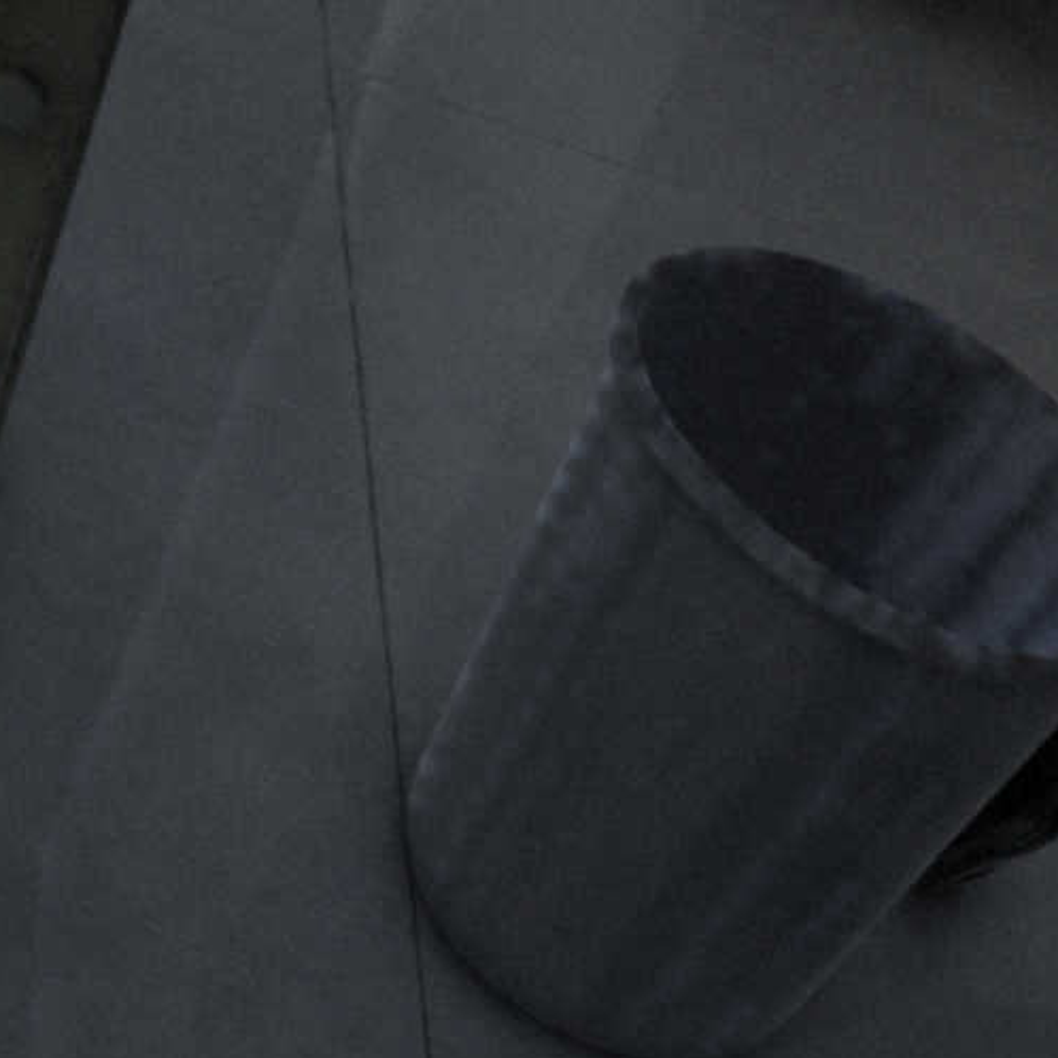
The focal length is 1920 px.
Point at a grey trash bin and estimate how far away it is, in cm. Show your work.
Pixel: (778, 487)
Edge pixels: (439, 923), (1000, 355)
Size in the image = sqrt((1000 - 439)**2 + (923 - 355)**2) = 798 px
Real size ~ 31.5 cm
Distance = focal length * real size / size in the image = 1920 * 31.5 / 798 = 75.8 cm
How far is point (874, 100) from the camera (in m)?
1.671
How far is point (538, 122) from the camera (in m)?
1.325
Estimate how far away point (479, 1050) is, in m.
0.717
